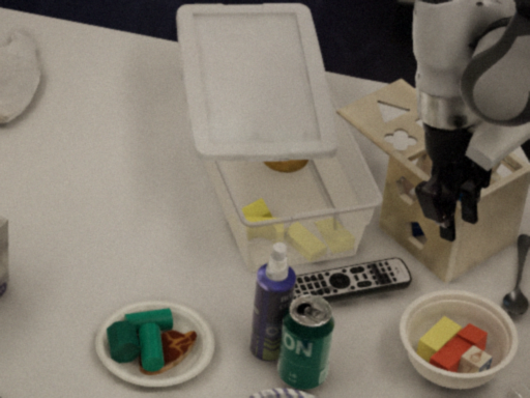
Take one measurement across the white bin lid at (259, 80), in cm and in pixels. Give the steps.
Actual size ≈ 20.6 cm
Edge pixels: (183, 88), (325, 75)
Size in the image = √((325 - 183)² + (88 - 75)²) = 143 px
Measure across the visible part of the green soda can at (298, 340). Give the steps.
Actual size ≈ 6.6 cm
Edge pixels: (280, 338), (332, 345)
Size in the image = √((332 - 280)² + (345 - 338)²) = 52 px
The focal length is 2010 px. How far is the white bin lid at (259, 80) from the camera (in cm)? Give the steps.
Depth = focal length × actual size / size in the image = 2010 × 20.6 / 143 = 289.6 cm
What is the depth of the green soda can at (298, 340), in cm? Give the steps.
Depth = focal length × actual size / size in the image = 2010 × 6.6 / 52 = 255.1 cm
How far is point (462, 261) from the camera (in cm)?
273.9
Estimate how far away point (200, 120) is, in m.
2.762
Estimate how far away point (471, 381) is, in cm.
257.0
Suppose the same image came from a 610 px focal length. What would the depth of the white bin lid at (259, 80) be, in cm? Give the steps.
Depth = focal length × actual size / size in the image = 610 × 20.6 / 143 = 87.9 cm
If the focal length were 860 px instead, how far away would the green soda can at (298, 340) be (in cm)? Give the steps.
Depth = focal length × actual size / size in the image = 860 × 6.6 / 52 = 109.2 cm
